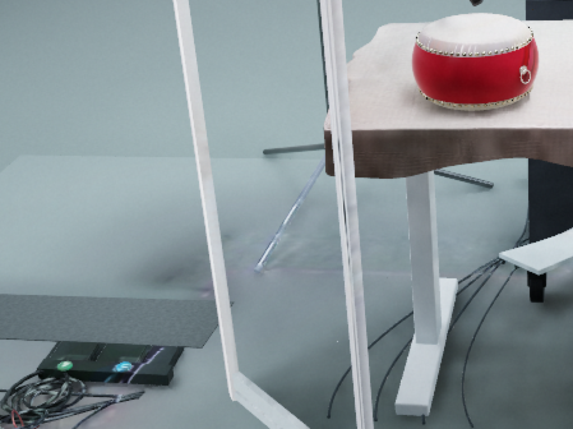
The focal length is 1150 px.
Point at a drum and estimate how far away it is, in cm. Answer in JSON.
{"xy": [480, 79], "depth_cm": 205.2}
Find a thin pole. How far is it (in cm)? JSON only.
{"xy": [263, 262], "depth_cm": 298.3}
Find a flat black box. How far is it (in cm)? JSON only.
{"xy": [111, 365], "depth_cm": 257.1}
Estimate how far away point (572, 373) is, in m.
2.48
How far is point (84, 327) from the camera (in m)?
2.79
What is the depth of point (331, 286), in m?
2.89
